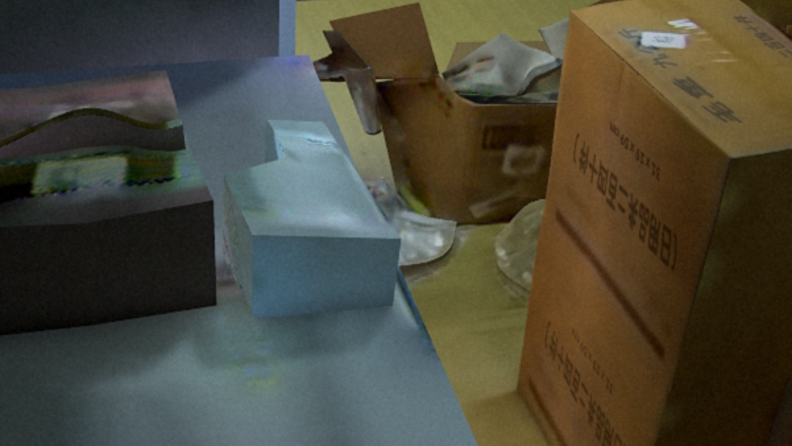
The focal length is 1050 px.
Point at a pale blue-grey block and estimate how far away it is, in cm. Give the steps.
Pixel: (336, 234)
Opposite edges: (222, 218), (387, 218)
Apparent size = 387 − 222 = 165 px
Physical size ≈ 7.3 cm
Distance from the camera = focal length × physical size / apparent size = 1050 × 7.3 / 165 = 46.5 cm
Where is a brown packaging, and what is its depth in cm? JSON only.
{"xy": [336, 65], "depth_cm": 167.4}
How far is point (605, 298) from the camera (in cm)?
120.3
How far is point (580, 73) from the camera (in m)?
1.18
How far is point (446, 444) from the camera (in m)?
0.39
